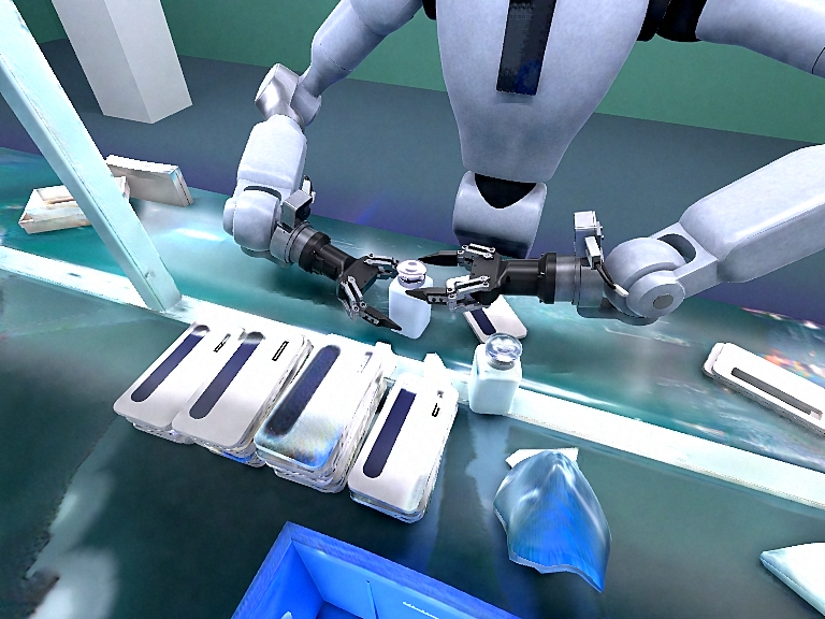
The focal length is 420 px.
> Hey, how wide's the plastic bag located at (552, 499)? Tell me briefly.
Close to 0.096 meters.
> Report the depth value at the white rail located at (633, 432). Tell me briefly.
Maybe 0.541 meters.
